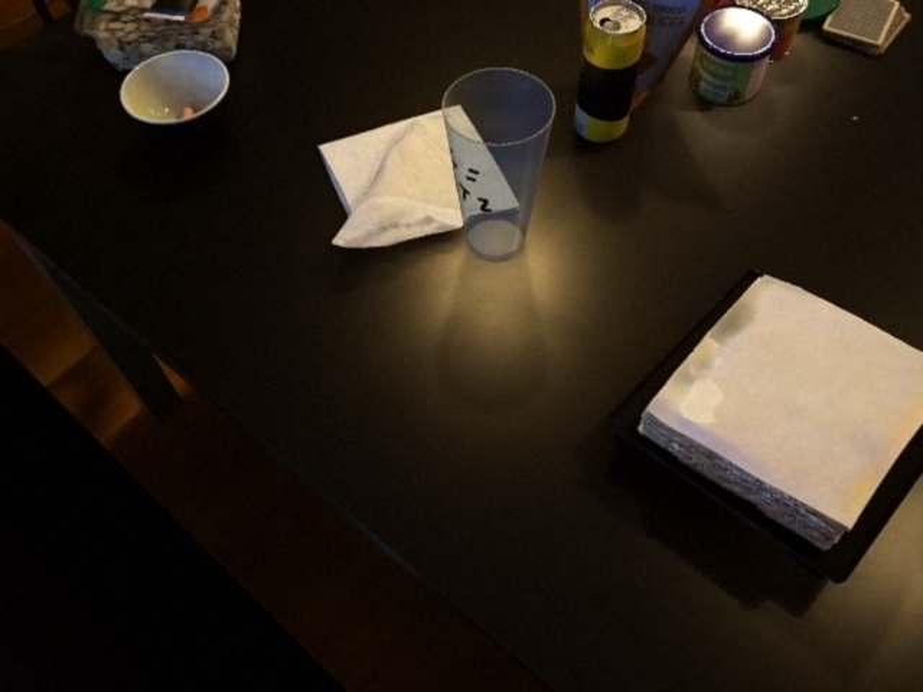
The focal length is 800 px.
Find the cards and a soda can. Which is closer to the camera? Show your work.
Cards: at (870, 20), depth ≈ 95.3 cm
Soda can: at (609, 43), depth ≈ 75.8 cm
Comparison: 75.8 < 95.3
Closer to the camera: soda can
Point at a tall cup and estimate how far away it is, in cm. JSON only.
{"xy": [488, 159], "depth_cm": 65.1}
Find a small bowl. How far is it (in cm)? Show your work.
Pixel: (153, 113)
Opposite edges: (121, 100), (232, 100)
Size in pixels = 232 - 121 = 111 px
Real size ≈ 11.3 cm
Depth = focal length × real size / size in pixels = 800 × 11.3 / 111 = 81.4 cm
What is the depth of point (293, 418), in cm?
70.3
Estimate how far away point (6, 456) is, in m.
1.004
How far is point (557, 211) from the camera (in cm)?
82.5
